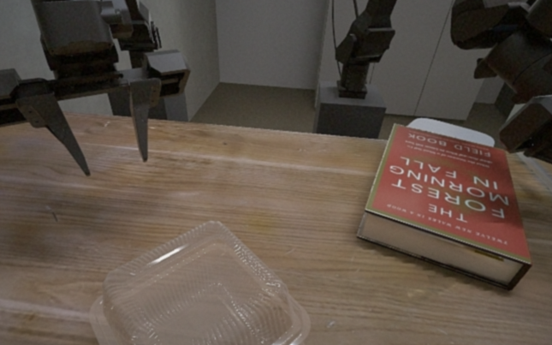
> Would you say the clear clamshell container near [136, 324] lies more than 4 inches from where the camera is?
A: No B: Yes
B
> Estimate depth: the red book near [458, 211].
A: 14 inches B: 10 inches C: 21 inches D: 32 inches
A
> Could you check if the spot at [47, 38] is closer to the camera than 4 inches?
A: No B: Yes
A
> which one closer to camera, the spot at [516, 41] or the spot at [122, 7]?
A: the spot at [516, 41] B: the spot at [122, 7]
B
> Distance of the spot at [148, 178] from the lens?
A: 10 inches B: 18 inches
B
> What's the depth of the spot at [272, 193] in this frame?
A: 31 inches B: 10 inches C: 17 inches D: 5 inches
C
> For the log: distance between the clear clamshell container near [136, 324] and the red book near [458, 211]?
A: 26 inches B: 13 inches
B
